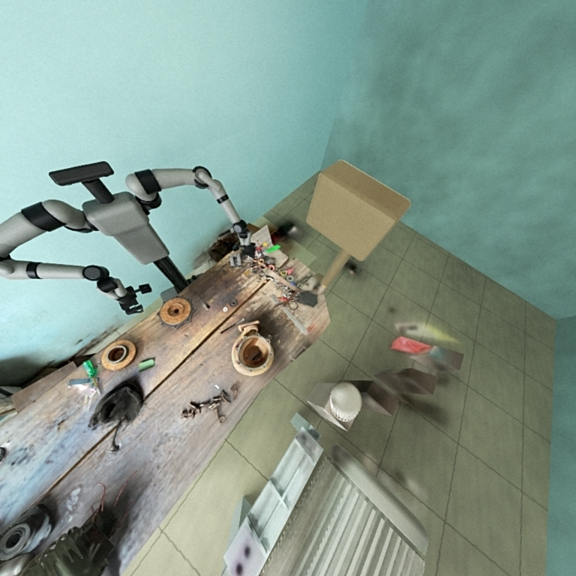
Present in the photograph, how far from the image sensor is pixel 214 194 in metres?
0.926

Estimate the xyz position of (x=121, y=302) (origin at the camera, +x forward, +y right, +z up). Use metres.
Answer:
(0.839, -0.766, -0.067)

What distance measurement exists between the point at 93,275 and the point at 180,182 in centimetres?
52.7

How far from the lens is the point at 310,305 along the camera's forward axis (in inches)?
47.21

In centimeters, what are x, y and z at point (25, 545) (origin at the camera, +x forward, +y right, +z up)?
(60.9, -88.0, -86.2)

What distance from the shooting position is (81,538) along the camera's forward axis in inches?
23.85

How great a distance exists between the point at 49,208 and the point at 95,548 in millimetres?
1159

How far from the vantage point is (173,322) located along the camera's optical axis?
3.165ft

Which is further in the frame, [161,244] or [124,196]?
[161,244]

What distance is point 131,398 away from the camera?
0.840 metres

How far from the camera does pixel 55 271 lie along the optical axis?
26.62 inches

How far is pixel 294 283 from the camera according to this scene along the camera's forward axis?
1261 millimetres

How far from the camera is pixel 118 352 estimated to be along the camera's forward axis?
0.922m

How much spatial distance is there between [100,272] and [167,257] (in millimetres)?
629

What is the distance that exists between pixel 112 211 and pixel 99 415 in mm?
899

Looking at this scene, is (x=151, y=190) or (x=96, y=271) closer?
(x=96, y=271)
